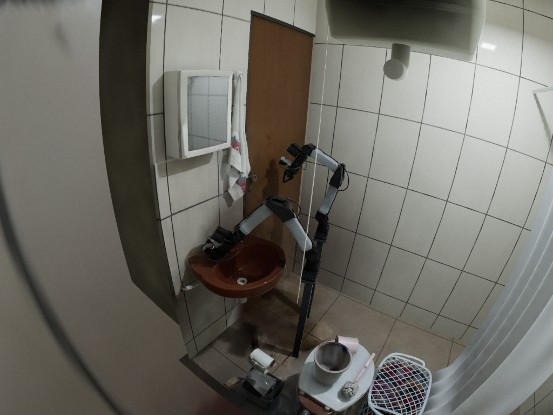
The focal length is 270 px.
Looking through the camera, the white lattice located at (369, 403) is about 1.09 m away.
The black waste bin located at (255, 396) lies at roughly 1.28 m from the camera.
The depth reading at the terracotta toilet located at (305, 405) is 1.07 m.
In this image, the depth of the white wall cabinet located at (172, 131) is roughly 1.01 m.
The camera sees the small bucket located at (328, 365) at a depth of 1.25 m.
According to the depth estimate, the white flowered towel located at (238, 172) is 1.42 m from the camera.
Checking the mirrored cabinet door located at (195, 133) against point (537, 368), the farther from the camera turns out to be the mirrored cabinet door located at (195, 133).
